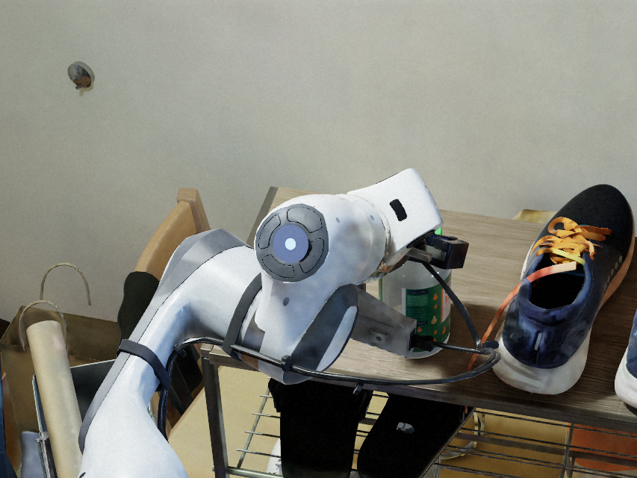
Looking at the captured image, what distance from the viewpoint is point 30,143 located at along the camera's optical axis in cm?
336.0

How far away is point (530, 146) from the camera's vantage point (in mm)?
2747

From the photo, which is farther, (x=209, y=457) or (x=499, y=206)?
(x=499, y=206)

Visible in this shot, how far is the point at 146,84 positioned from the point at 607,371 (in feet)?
4.631

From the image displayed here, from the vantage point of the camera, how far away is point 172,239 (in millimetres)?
2901

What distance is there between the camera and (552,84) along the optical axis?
8.686 feet

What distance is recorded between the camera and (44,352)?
7.433ft

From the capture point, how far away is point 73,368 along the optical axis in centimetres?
230.4

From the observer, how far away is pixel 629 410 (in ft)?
6.082

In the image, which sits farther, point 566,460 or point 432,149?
point 432,149

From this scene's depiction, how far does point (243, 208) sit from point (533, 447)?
3.254ft

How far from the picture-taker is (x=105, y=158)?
3.279m

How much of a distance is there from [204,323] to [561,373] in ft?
1.447

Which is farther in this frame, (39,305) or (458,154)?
(39,305)

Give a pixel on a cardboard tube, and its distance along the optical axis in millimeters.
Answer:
(66, 436), 2215 millimeters

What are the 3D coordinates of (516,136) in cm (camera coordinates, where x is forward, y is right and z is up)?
(274.8, 31.4, 16.3)

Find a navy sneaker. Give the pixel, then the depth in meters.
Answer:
(553,331), 1.806 meters

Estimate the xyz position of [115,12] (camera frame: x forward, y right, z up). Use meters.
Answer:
(3.013, -0.354, 0.395)

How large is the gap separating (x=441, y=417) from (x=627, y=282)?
286mm
